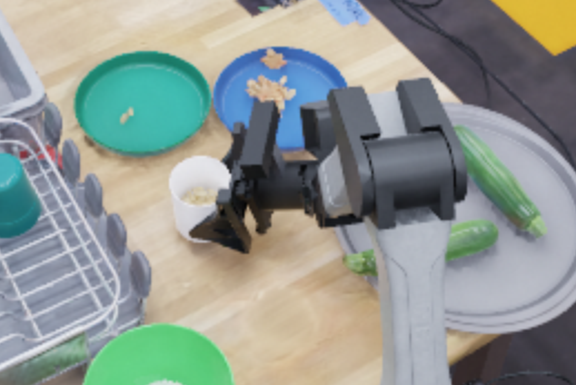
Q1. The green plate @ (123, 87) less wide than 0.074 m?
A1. no

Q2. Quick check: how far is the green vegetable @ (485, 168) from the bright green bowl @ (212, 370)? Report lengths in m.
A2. 0.44 m

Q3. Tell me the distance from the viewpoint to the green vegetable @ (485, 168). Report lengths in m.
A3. 1.38 m

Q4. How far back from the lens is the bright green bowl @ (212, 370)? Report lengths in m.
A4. 1.18 m

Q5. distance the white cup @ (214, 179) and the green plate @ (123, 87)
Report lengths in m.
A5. 0.25 m

